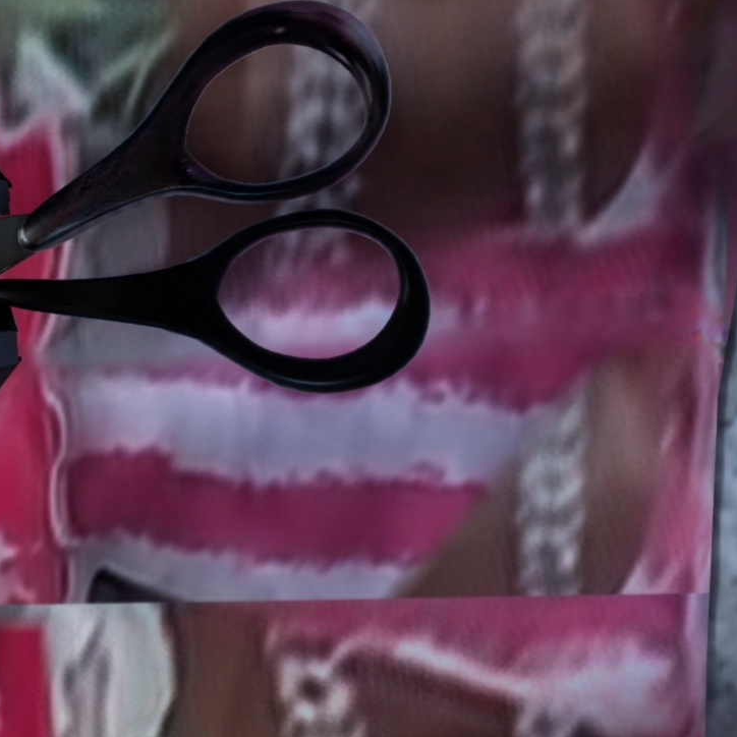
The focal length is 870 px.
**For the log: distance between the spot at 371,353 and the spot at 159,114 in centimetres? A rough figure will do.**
6 cm.

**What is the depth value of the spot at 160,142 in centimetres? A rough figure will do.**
15 cm.

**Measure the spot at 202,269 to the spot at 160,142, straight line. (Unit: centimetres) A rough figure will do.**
2 cm.

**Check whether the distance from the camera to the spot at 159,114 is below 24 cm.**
Yes.

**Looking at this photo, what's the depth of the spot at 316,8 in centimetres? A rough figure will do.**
15 cm.

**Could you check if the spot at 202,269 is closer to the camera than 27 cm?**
Yes.

